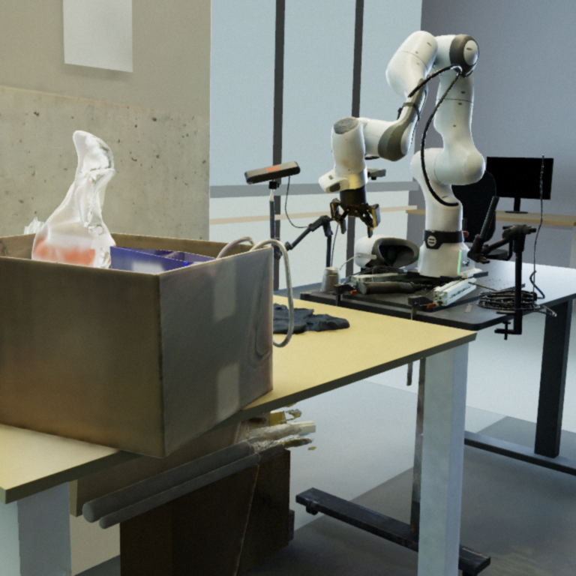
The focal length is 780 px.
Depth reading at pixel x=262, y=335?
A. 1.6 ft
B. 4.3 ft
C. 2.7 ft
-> B. 4.3 ft
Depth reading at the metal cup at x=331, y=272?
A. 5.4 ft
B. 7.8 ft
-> B. 7.8 ft
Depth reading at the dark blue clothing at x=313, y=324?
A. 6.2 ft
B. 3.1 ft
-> A. 6.2 ft
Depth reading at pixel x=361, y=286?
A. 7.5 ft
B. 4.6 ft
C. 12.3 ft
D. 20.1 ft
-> A. 7.5 ft
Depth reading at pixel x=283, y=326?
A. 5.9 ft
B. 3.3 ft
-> A. 5.9 ft
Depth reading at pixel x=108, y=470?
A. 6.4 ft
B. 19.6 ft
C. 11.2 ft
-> A. 6.4 ft
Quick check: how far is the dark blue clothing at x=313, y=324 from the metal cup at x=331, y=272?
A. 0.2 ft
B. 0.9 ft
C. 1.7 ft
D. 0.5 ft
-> C. 1.7 ft
